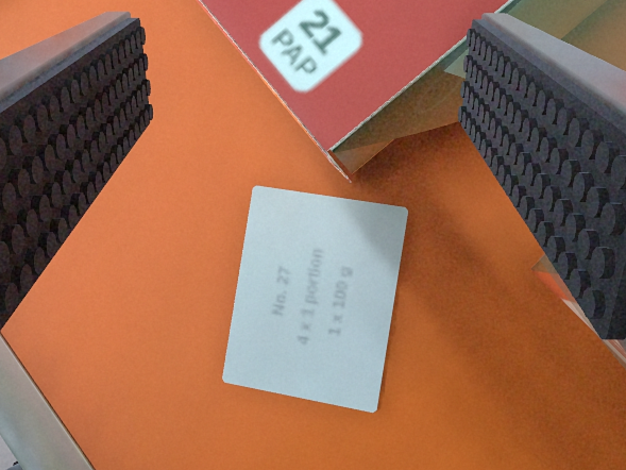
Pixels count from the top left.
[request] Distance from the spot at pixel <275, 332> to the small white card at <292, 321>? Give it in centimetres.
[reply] about 0.6 cm
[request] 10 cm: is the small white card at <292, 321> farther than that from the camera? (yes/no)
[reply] yes
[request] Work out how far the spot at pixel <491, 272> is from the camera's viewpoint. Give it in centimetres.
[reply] about 19.6 cm
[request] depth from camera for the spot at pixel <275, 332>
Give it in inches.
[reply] about 8.0 in
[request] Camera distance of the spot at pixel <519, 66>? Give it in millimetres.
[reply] about 95 mm
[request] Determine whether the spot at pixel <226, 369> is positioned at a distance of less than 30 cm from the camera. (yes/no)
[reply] yes
